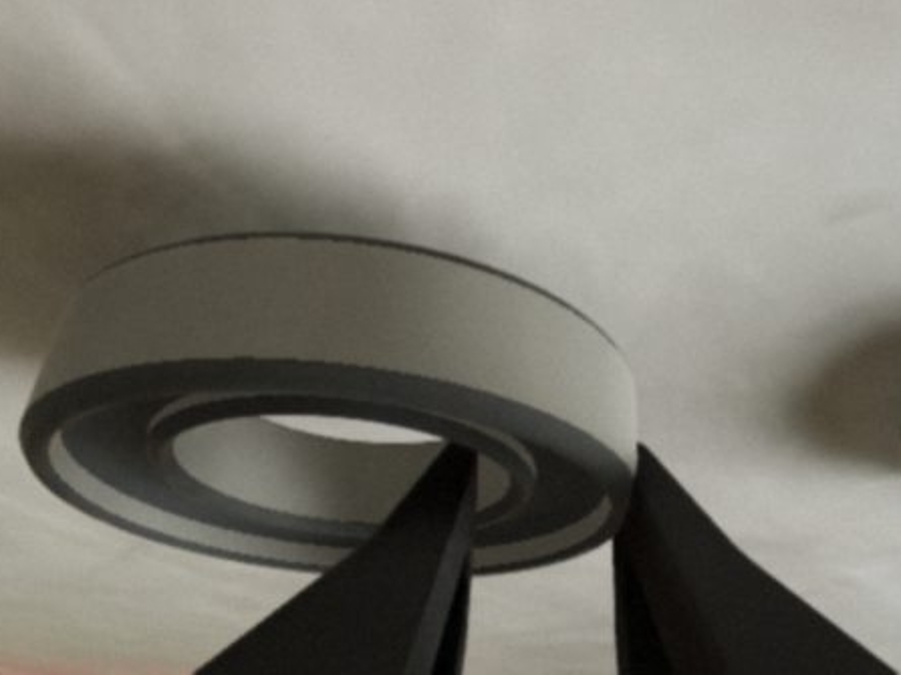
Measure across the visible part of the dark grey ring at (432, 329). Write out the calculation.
Actual span ≈ 6.3 cm
Edge pixels: (40, 367), (636, 442)
Span in the image = √((636 - 40)² + (442 - 367)²) = 601 px
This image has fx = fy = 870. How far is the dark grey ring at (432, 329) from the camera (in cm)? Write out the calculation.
Distance = focal length × actual span / span in the image = 870 × 6.3 / 601 = 9.1 cm
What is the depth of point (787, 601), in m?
0.073
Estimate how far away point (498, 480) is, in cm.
12.0
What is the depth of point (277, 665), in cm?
6.1
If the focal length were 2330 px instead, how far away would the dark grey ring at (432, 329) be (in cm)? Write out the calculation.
Distance = focal length × actual span / span in the image = 2330 × 6.3 / 601 = 24.4 cm
